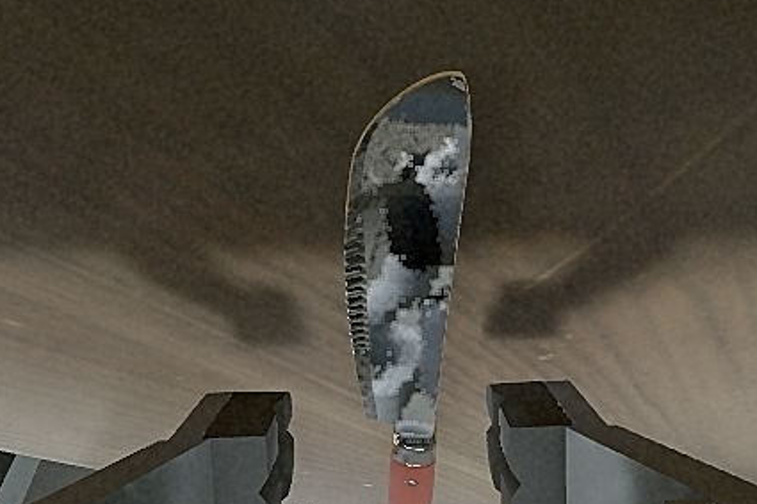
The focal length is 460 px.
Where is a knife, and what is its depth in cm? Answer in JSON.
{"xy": [406, 170], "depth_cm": 5.8}
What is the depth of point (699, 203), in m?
0.068
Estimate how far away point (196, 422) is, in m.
0.072
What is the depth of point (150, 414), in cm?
13.0
